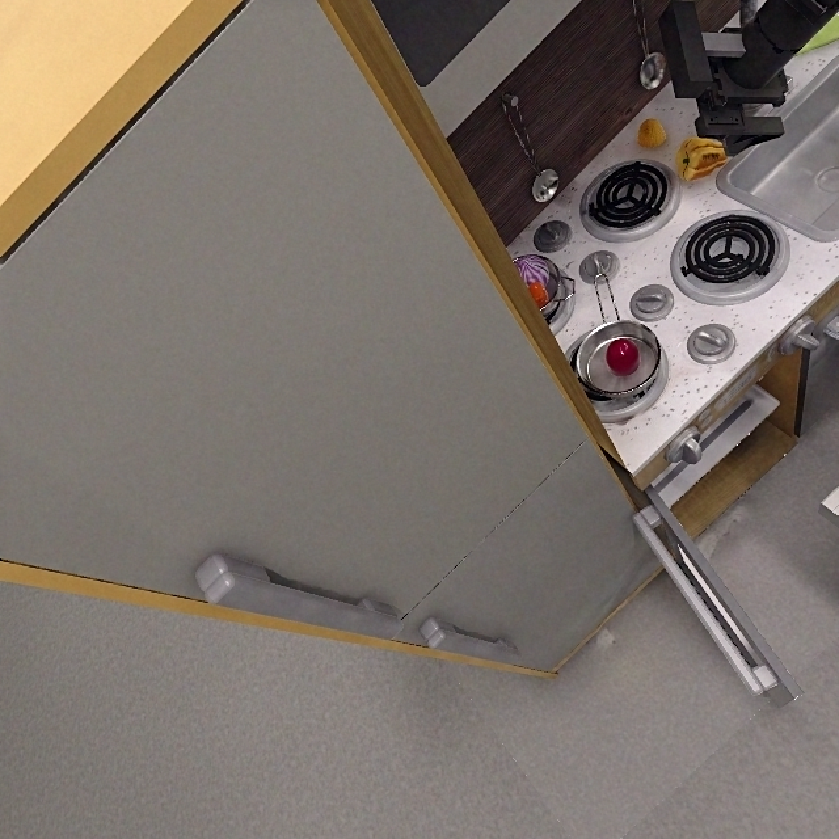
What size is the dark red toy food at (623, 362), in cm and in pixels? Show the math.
Physical size ≈ 4.7 cm
Edge pixels: (623, 338), (623, 376)
Size in the image = 376 - 338 = 38 px
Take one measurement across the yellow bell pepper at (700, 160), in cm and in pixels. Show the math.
Physical size ≈ 5.2 cm
Edge pixels: (692, 137), (706, 176)
Size in the image = sqrt((706 - 692)^2 + (176 - 137)^2) = 41 px
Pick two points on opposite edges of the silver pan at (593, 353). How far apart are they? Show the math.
Physical size ≈ 8.5 cm
Edge pixels: (591, 332), (660, 348)
Size in the image = sqrt((660 - 591)^2 + (348 - 332)^2) = 71 px
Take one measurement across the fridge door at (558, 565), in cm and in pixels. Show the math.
Physical size ≈ 28.1 cm
Edge pixels: (465, 656), (627, 498)
Size in the image = sqrt((627 - 465)^2 + (656 - 498)^2) = 226 px
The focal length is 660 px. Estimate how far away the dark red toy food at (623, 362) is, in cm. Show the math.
Depth = focal length * physical size / size in the image = 660 * 4.7 / 38 = 81.6 cm
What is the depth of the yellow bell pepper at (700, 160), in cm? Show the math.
Depth = focal length * physical size / size in the image = 660 * 5.2 / 41 = 83.7 cm
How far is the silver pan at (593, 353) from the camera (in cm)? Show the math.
Depth = focal length * physical size / size in the image = 660 * 8.5 / 71 = 79.0 cm
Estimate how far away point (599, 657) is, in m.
1.22
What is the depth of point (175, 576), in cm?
41.7
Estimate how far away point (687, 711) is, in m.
1.13
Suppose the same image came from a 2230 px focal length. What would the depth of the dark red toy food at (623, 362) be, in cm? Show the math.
Depth = focal length * physical size / size in the image = 2230 * 4.7 / 38 = 275.8 cm
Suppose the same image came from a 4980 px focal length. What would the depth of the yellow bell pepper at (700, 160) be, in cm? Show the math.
Depth = focal length * physical size / size in the image = 4980 * 5.2 / 41 = 631.6 cm
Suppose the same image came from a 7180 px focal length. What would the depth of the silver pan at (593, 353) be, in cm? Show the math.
Depth = focal length * physical size / size in the image = 7180 * 8.5 / 71 = 859.6 cm
